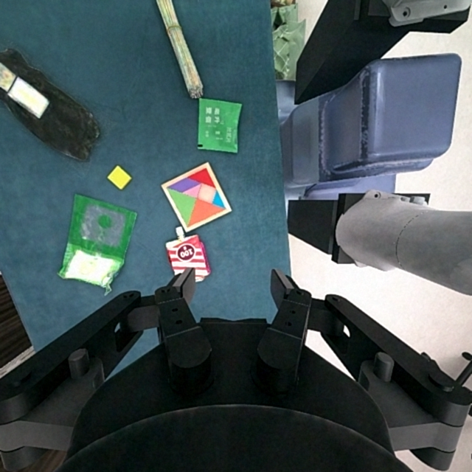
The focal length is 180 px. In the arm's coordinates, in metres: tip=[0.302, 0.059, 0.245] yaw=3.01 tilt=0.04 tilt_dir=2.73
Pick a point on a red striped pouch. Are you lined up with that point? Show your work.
Red striped pouch: pixel (186, 253)
Where the gripper would land: (229, 227)
Error right in the image: about -0.096 m
Error up in the image: about -0.058 m
Image right, in the arm's axes = (cos(yaw), sin(yaw)) = (cos(3.01), sin(3.01)) = (-0.991, 0.131)
Image up, in the arm's axes = (-sin(yaw), cos(yaw)) = (-0.131, -0.991)
Move = error right * image right + error up * image up = -0.096 * (-0.991, 0.131) + (-0.058) * (-0.131, -0.991) = (0.103, 0.045) m
Target = tip + move = (0.302, 0.059) + (0.103, 0.045) = (0.405, 0.104) m
Length of the move = sqrt(0.103^2 + 0.045^2) = 0.112 m
Lined up (within 0.02 m)? 0.112 >= 0.02, so no
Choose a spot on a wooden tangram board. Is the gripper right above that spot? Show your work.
Wooden tangram board: pixel (208, 192)
Where the gripper would land: (229, 227)
Error right in the image: about -0.050 m
Error up in the image: about 0.080 m
Image right, in the arm's axes = (cos(yaw), sin(yaw)) = (cos(3.01), sin(3.01)) = (-0.991, 0.131)
Image up, in the arm's axes = (-sin(yaw), cos(yaw)) = (-0.131, -0.991)
Move = error right * image right + error up * image up = -0.050 * (-0.991, 0.131) + 0.080 * (-0.131, -0.991) = (0.039, -0.086) m
Target = tip + move = (0.302, 0.059) + (0.039, -0.086) = (0.341, -0.027) m
Length of the move = sqrt(0.039^2 + (-0.086)^2) = 0.094 m
Lined up (within 0.02 m)? 0.094 >= 0.02, so no
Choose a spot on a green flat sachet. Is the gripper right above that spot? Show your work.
Green flat sachet: pixel (215, 136)
Where the gripper would land: (229, 227)
Error right in the image: about -0.034 m
Error up in the image: about 0.200 m
Image right, in the arm's axes = (cos(yaw), sin(yaw)) = (cos(3.01), sin(3.01)) = (-0.991, 0.131)
Image up, in the arm's axes = (-sin(yaw), cos(yaw)) = (-0.131, -0.991)
Move = error right * image right + error up * image up = -0.034 * (-0.991, 0.131) + 0.200 * (-0.131, -0.991) = (0.007, -0.203) m
Target = tip + move = (0.302, 0.059) + (0.007, -0.203) = (0.309, -0.144) m
Length of the move = sqrt(0.007^2 + (-0.203)^2) = 0.203 m
Lined up (within 0.02 m)? 0.203 >= 0.02, so no
